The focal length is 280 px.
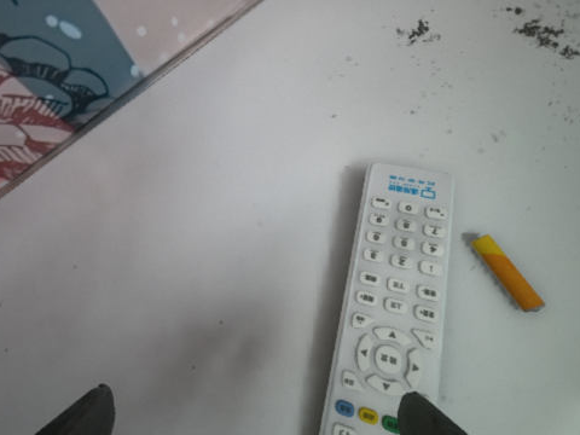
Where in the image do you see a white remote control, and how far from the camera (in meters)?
(405, 300), 0.156 meters

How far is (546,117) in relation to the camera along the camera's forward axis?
220mm

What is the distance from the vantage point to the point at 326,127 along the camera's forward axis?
222 millimetres

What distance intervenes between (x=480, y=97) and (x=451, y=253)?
0.409ft

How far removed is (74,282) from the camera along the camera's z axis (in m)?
0.179

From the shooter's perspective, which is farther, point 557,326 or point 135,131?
point 135,131

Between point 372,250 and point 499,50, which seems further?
point 499,50

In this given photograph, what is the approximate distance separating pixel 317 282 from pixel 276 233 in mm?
41

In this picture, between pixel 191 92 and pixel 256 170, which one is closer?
pixel 256 170

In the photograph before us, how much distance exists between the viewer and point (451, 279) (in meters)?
0.179

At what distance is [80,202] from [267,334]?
17.2cm

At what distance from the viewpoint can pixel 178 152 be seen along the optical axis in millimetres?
216

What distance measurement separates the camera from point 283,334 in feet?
0.550

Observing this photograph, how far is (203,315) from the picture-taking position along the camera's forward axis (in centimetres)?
17.1

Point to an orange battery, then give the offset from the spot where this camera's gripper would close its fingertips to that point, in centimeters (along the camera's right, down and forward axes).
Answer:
(525,294), offset (13.3, -1.9, 7.8)

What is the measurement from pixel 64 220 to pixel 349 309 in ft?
0.692

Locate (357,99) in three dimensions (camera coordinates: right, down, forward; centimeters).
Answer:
(5.0, -9.2, 23.1)

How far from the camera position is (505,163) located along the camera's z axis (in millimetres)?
207

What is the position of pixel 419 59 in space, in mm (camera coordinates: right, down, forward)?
(101, -126, 244)
